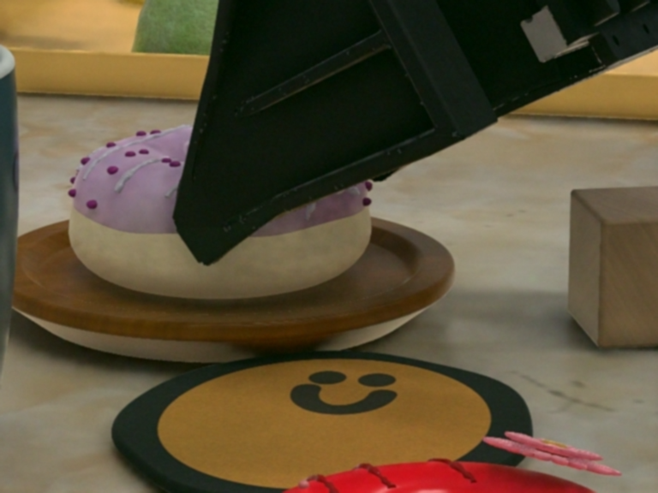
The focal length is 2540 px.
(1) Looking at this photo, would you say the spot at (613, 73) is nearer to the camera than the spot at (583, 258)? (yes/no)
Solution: No.
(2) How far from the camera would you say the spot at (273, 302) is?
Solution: ~563 millimetres.
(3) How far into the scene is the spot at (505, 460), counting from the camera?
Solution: ~483 millimetres.
